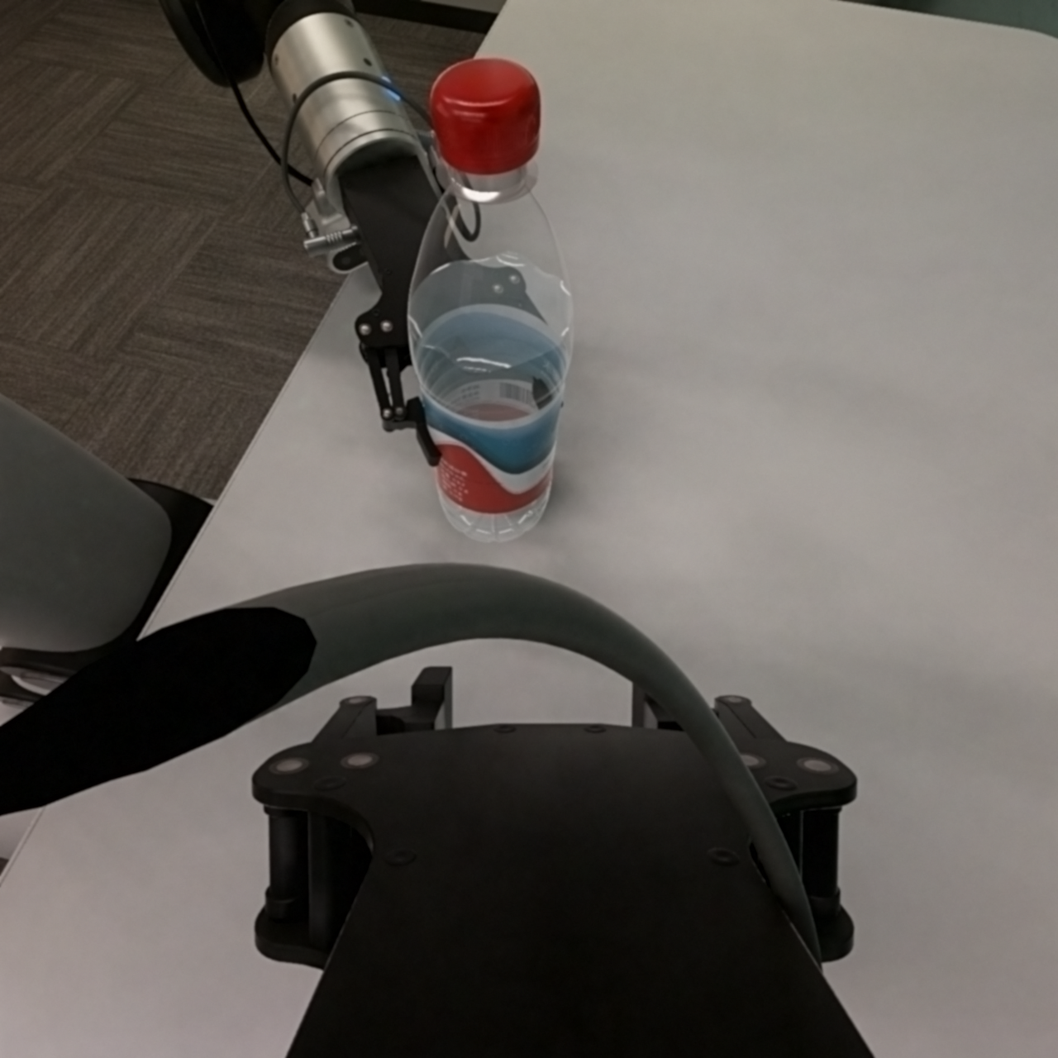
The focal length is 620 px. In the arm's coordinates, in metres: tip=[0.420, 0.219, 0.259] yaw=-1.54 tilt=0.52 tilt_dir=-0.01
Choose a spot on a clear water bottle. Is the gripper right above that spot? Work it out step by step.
Clear water bottle: pixel (492, 388)
Spot straight below the gripper: (528, 775)
Offset right in the picture ≈ -0.017 m
Offset up in the picture ≈ 0.127 m
Picture right, in the arm's axes = (cos(yaw), sin(yaw)) = (cos(-1.54), sin(-1.54)) = (0.031, -1.000)
Picture up, in the arm's axes = (-sin(yaw), cos(yaw)) = (1.000, 0.031)
Move = offset right * picture right + offset up * picture up = -0.017 * (0.031, -1.000) + 0.127 * (1.000, 0.031) = (0.126, 0.021) m
Target = tip + move = (0.420, 0.219) + (0.126, 0.021) = (0.546, 0.240) m
Distance to move = sqrt(0.126^2 + 0.021^2) = 0.128 m
Lined up (within 0.02 m)? 0.128 >= 0.02, so no
